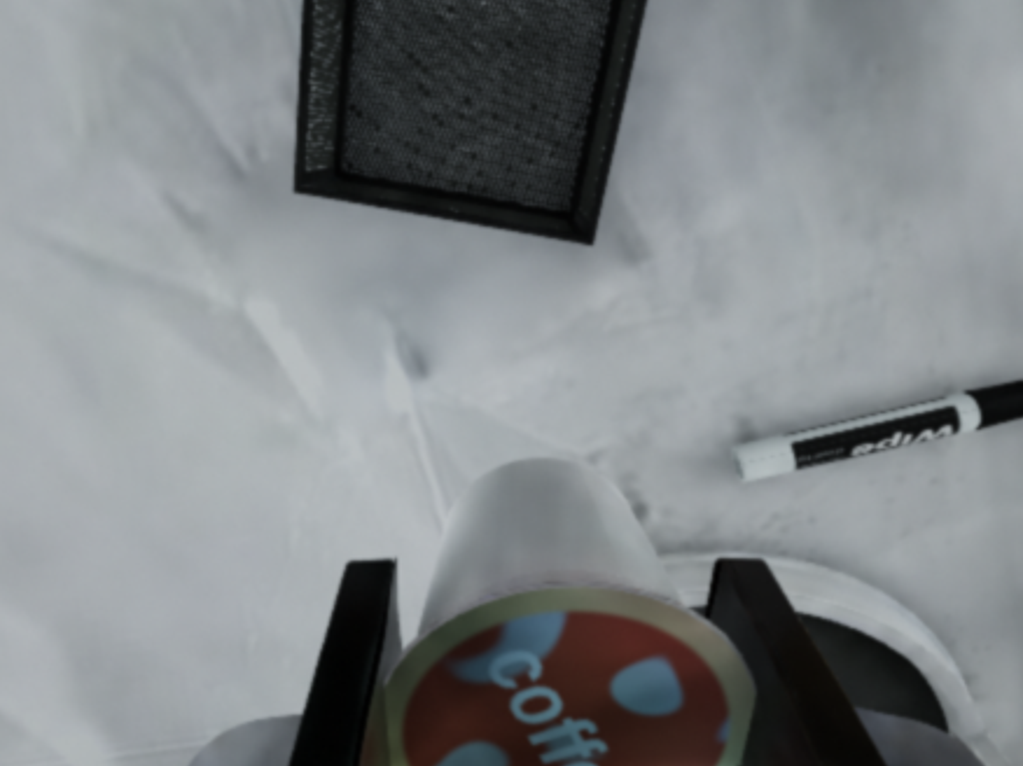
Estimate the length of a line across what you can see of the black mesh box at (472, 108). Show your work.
Physical size: about 10.5 cm
Endpoints: (298, 100), (620, 115)
Size in the image = sqrt((620 - 298)^2 + (115 - 100)^2) = 322 px
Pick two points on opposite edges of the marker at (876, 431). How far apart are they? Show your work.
Physical size: about 10.3 cm
Endpoints: (733, 464), (979, 408)
Size in the image = sqrt((979 - 733)^2 + (464 - 408)^2) = 252 px
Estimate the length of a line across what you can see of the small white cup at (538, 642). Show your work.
Physical size: about 3.9 cm
Endpoints: (411, 642), (731, 642)
Size in the image = 731 - 411 = 320 px
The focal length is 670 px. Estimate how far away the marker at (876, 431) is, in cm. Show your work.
Depth = focal length * physical size / size in the image = 670 * 10.3 / 252 = 27.4 cm
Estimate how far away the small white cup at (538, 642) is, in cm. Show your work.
Depth = focal length * physical size / size in the image = 670 * 3.9 / 320 = 8.2 cm
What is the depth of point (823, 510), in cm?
32.1
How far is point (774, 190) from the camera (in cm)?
26.6
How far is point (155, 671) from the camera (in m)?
0.37
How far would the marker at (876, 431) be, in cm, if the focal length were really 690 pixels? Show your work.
Depth = focal length * physical size / size in the image = 690 * 10.3 / 252 = 28.2 cm
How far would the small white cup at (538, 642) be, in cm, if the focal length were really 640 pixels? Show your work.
Depth = focal length * physical size / size in the image = 640 * 3.9 / 320 = 7.8 cm
